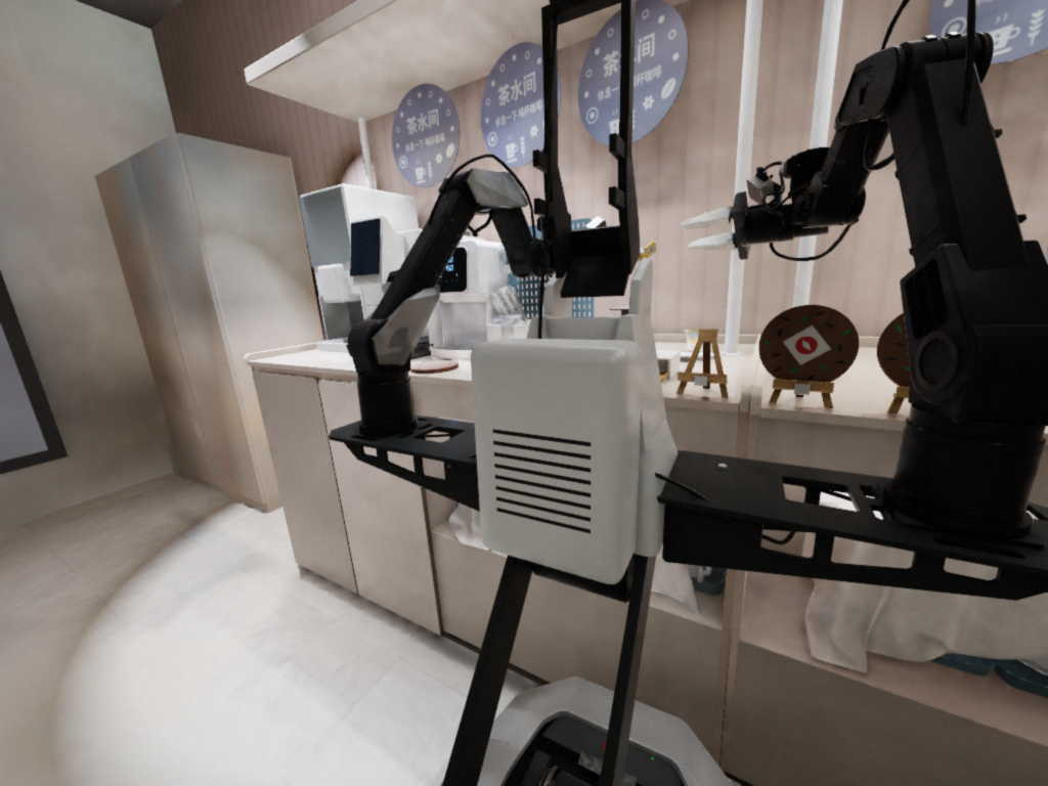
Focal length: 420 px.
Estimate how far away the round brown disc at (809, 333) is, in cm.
70.0
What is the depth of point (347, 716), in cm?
112.3
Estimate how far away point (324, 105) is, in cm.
168.3
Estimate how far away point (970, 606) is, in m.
0.72
